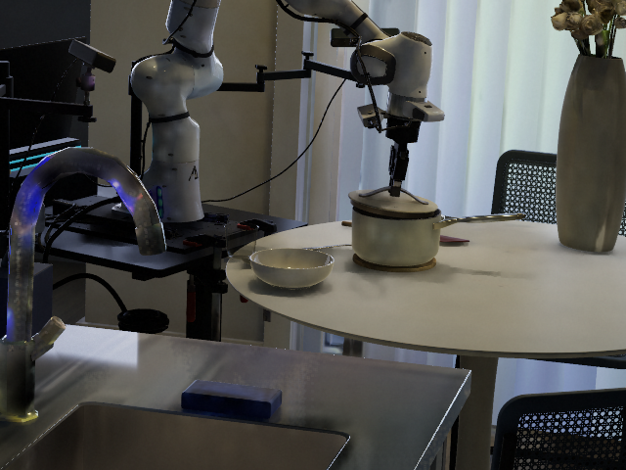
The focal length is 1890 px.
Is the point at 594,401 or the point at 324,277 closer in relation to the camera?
the point at 594,401

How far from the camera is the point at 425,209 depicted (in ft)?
13.637

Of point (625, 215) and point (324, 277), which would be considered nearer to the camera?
point (324, 277)

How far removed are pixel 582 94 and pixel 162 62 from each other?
3.160 feet

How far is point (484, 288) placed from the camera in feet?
13.283

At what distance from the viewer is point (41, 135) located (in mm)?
4746

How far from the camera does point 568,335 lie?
12.223 ft

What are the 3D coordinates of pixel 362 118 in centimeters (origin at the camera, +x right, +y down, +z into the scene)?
(10.7, -25.0, 408.7)

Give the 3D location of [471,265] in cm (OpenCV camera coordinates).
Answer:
(35.6, 6.9, 423.3)

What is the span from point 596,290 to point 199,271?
908 mm

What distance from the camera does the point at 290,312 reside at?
381.0 centimetres

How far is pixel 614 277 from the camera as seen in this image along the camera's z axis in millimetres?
4177

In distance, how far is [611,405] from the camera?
10.207 ft

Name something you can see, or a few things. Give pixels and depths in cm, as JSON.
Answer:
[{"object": "chair", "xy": [509, 411], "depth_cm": 307.4}, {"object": "sponge", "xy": [211, 398], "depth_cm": 260.9}, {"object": "white pot", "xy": [400, 242], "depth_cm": 412.2}, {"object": "cream saucepan lid", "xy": [401, 207], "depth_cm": 414.1}]

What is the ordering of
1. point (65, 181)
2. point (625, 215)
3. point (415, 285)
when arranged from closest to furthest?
point (415, 285)
point (65, 181)
point (625, 215)

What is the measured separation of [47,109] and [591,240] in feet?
4.391

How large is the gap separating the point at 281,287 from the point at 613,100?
2.997ft

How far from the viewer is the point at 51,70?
4.683 m
